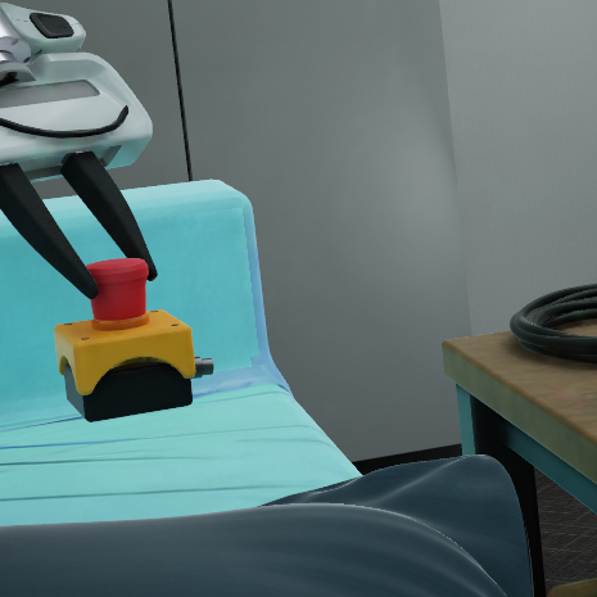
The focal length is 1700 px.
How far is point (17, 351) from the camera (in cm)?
158.0
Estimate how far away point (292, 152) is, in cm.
280.6
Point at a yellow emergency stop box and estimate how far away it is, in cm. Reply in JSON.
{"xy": [126, 356], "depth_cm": 105.9}
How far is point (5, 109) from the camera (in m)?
1.106
